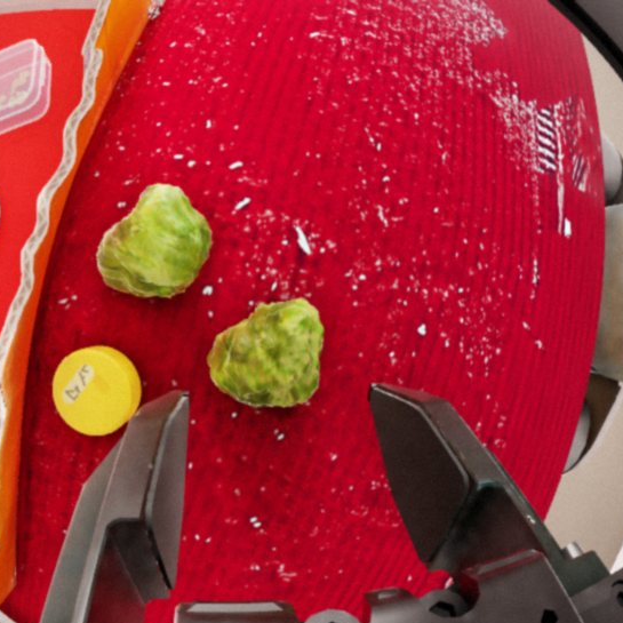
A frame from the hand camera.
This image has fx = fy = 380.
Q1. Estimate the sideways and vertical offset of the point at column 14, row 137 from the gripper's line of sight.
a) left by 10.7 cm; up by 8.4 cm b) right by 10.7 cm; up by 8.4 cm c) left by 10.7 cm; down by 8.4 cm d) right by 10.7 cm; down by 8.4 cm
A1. a

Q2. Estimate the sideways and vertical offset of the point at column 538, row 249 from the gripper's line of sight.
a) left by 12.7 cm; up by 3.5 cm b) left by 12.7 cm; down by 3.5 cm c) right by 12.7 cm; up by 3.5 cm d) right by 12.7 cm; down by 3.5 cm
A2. c

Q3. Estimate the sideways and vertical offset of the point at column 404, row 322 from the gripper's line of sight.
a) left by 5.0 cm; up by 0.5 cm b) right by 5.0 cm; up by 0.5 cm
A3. b

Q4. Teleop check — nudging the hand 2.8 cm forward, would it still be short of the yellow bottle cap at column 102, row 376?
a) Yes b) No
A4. b

